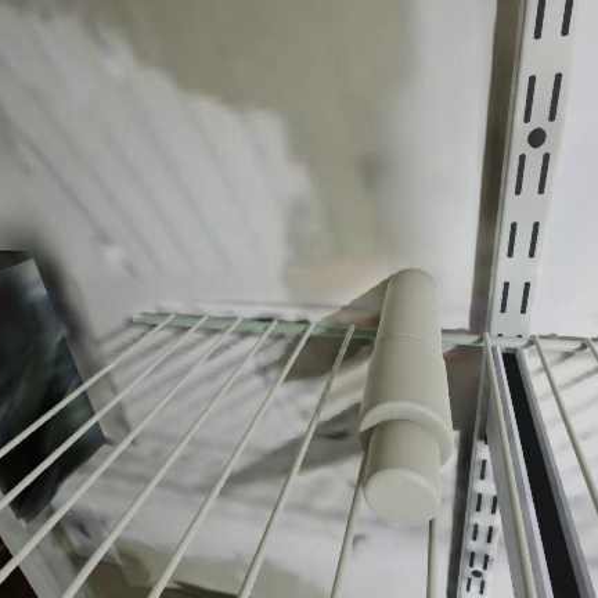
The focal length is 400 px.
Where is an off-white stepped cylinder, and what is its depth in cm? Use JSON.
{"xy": [403, 375], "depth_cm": 14.1}
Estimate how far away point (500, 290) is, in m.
0.21
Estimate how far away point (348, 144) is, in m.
0.22
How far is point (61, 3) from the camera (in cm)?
22.5
